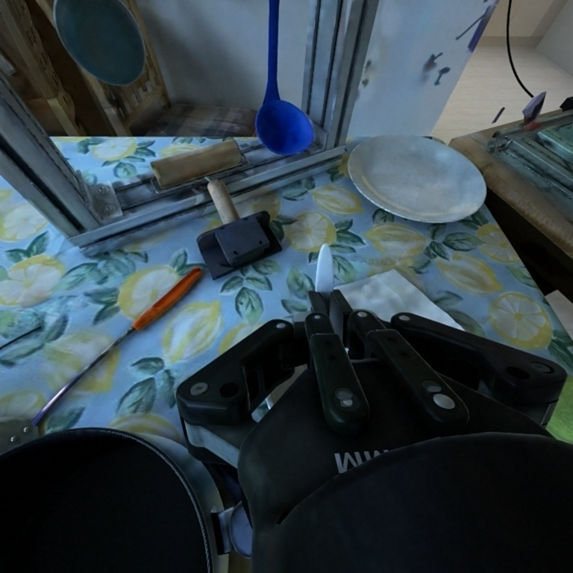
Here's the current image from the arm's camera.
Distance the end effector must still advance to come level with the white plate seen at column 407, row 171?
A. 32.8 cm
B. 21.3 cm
A
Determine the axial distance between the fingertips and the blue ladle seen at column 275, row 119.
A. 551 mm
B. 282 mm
B
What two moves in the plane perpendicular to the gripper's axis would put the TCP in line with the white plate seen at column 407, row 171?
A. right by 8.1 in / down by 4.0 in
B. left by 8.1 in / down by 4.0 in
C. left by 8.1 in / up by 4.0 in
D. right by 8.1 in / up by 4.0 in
D
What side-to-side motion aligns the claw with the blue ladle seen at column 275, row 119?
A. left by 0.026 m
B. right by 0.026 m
A
